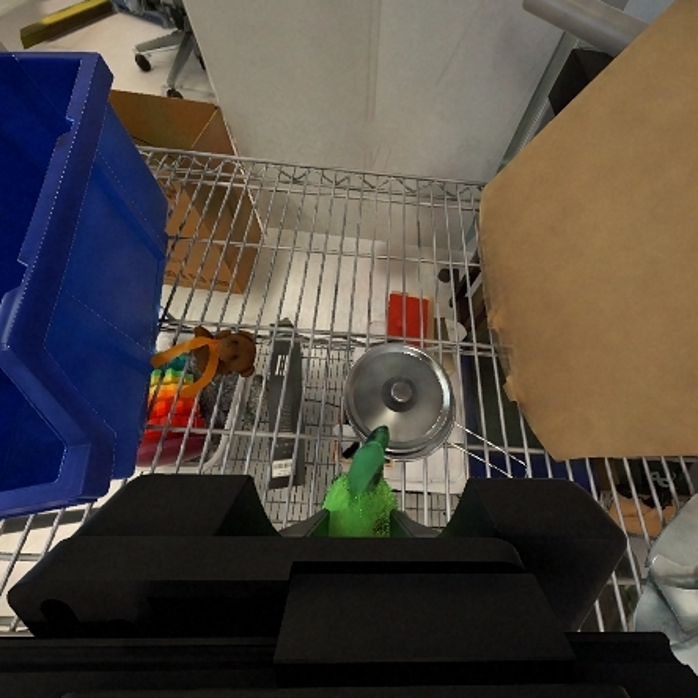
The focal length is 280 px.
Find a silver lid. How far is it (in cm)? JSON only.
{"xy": [370, 396], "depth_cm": 24.4}
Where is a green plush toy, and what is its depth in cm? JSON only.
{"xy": [362, 492], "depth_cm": 12.9}
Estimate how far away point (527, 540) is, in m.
0.039
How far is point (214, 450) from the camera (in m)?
0.754
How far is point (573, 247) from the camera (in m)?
0.267
